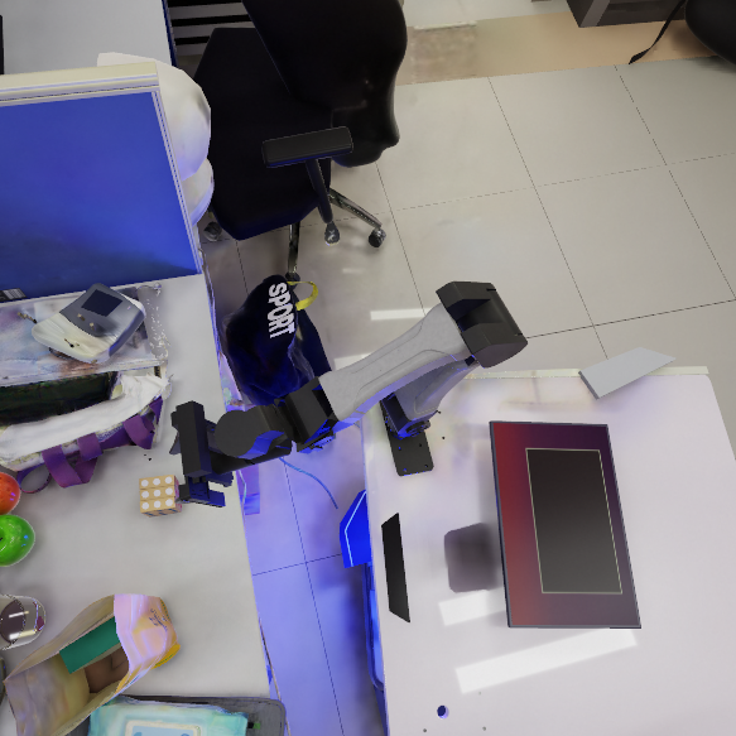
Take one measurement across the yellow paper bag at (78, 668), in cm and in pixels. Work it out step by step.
Actual span ≈ 9.9 cm
Endpoints: (55, 635), (104, 703)
Apparent span = sqrt((104 - 55)^2 + (703 - 635)^2) = 84 px
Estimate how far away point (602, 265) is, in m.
2.113
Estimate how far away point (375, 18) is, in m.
1.419
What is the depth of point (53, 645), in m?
0.669
